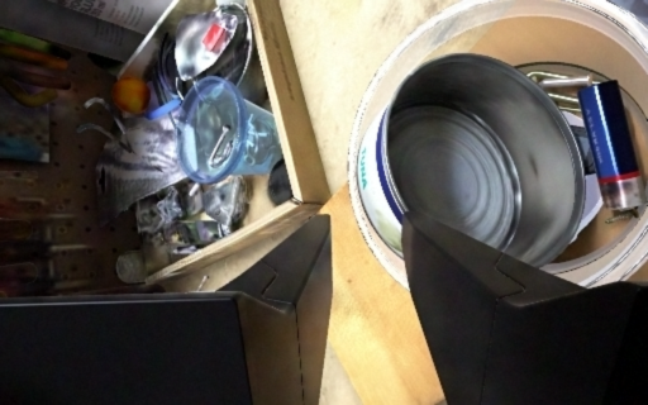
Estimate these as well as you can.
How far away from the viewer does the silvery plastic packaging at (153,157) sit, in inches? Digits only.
16.4
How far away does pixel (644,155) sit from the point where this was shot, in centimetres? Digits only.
16.8
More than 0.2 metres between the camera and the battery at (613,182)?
No.
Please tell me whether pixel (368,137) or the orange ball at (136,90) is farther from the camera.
orange ball at (136,90)
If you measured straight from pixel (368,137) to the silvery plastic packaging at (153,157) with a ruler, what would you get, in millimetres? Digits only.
317
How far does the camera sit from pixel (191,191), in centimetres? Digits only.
40.9
